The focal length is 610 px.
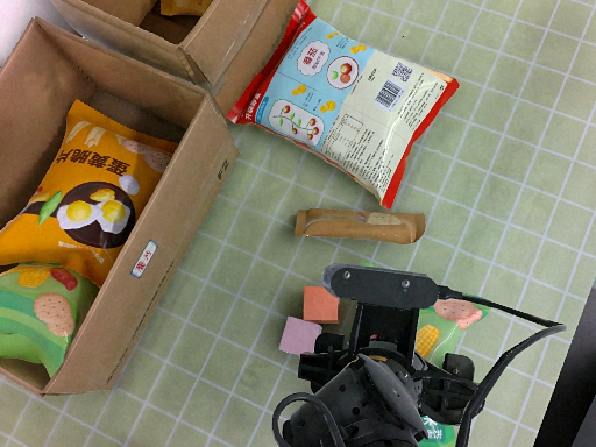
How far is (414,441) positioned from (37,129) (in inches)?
21.68

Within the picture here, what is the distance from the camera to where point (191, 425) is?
2.092 ft

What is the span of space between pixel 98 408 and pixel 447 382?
38.4 cm

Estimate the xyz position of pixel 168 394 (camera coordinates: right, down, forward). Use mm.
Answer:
(-139, 182, 648)

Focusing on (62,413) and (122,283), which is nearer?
(122,283)

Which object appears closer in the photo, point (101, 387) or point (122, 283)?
point (122, 283)

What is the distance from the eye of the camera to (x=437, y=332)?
0.553 meters

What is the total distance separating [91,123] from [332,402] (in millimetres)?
471

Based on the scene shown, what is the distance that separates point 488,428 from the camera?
0.609 metres

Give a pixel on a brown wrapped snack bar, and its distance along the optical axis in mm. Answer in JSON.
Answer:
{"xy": [390, 232], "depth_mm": 625}

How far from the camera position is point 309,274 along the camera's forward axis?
0.666 m

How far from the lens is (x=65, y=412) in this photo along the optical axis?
654mm

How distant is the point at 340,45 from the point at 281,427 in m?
0.409

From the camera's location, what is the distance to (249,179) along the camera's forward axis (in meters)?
0.699

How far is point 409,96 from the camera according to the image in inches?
25.39

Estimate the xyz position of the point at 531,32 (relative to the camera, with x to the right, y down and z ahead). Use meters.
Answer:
(0.274, -0.225, 0.712)

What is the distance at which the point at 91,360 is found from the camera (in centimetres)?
55.6

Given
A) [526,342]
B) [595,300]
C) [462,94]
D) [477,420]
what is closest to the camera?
[526,342]
